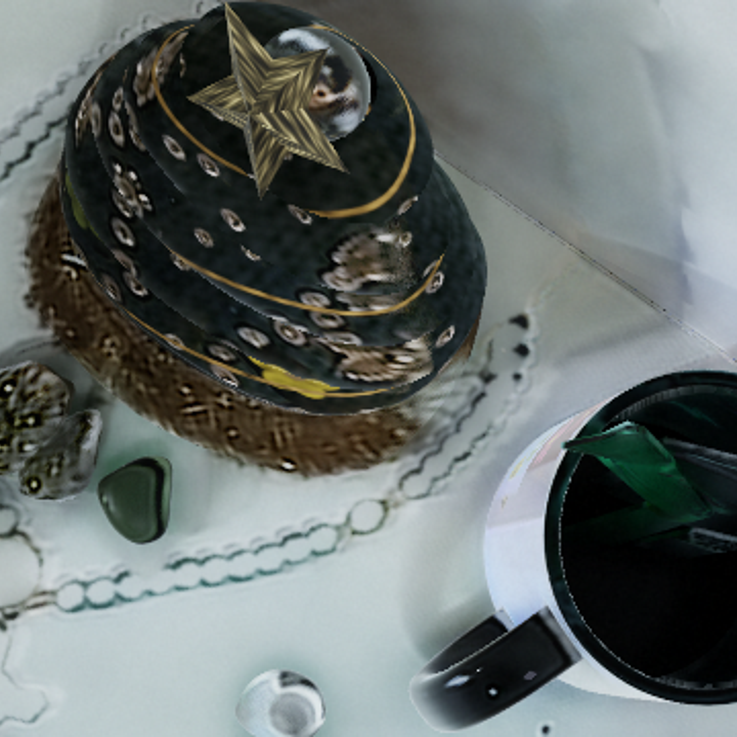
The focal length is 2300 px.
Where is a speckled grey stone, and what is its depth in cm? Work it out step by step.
Position in the image: (39, 408)
Edge pixels: (9, 474), (62, 376)
Apparent size = √((62 - 9)² + (474 - 376)²) = 111 px
Actual size ≈ 3.0 cm
Distance = focal length × actual size / apparent size = 2300 × 3.0 / 111 = 62.2 cm
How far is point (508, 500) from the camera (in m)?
0.619
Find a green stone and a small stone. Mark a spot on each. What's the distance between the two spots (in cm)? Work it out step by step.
Green stone: at (132, 504), depth ≈ 62.2 cm
Small stone: at (299, 709), depth ≈ 62.5 cm
Offset across the image ≈ 7.2 cm
Depth offset = 62.5 - 62.2 = 0.3 cm
Total distance = √(offset across the image² + depth offset²) = √(7.2² + 0.3²) = 7.2 cm
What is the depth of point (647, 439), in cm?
54.7
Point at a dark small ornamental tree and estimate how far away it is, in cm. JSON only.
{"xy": [267, 156], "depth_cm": 44.1}
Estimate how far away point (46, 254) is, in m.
0.632
